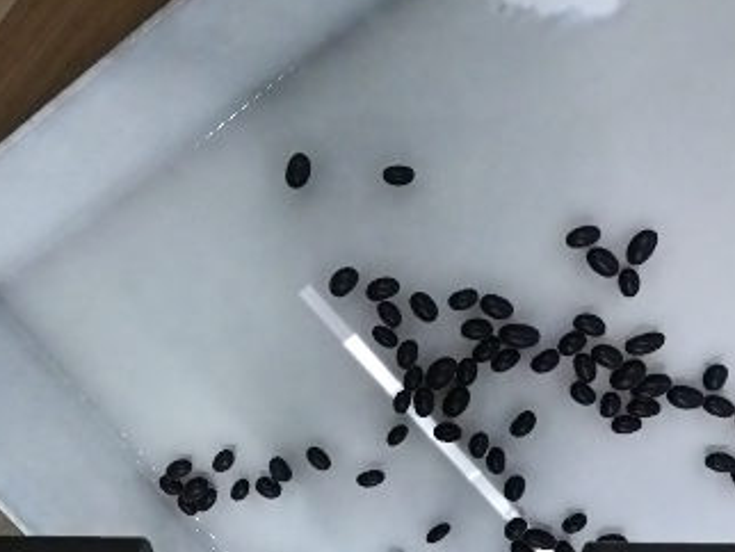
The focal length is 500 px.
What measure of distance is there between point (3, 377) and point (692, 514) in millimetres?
207

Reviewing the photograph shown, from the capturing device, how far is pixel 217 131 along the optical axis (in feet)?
0.424

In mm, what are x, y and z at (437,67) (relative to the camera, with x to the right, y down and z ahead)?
(17, -48, 121)

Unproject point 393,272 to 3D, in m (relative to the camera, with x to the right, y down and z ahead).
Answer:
(0.007, 0.000, 0.134)

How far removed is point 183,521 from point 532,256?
139 mm

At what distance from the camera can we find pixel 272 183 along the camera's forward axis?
13.1 cm

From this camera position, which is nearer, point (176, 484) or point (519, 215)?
point (519, 215)

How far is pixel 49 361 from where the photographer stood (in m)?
0.150

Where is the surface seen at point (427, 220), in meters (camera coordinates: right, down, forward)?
(0.016, -0.014, 0.130)

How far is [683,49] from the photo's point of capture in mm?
115

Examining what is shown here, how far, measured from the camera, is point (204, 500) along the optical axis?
155 millimetres

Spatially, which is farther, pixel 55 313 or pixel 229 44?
pixel 55 313

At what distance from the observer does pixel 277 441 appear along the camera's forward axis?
15.1cm

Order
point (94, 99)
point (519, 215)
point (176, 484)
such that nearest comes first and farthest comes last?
point (94, 99), point (519, 215), point (176, 484)

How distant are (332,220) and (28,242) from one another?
8.2 centimetres

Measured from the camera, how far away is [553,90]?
0.120m

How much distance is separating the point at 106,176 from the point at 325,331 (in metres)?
0.068

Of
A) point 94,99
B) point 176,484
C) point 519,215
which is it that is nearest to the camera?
point 94,99

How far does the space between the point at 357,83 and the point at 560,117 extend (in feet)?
0.161

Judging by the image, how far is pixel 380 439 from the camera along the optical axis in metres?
0.148

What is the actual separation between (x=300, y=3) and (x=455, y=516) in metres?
0.147

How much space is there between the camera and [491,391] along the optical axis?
0.462ft
